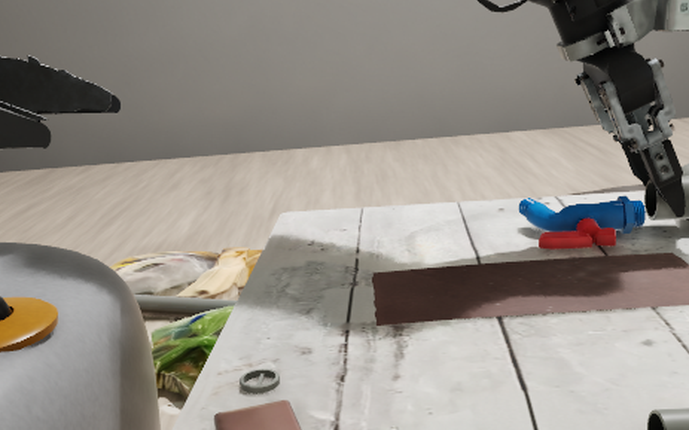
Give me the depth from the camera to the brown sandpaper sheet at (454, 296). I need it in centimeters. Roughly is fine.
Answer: 48 cm
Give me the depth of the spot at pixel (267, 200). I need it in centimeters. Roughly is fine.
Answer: 192 cm
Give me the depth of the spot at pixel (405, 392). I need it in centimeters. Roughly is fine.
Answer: 36 cm
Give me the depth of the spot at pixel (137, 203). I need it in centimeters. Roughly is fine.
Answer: 200 cm
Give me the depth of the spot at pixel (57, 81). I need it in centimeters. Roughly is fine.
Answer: 30 cm
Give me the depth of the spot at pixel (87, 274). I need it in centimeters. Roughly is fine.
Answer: 62 cm
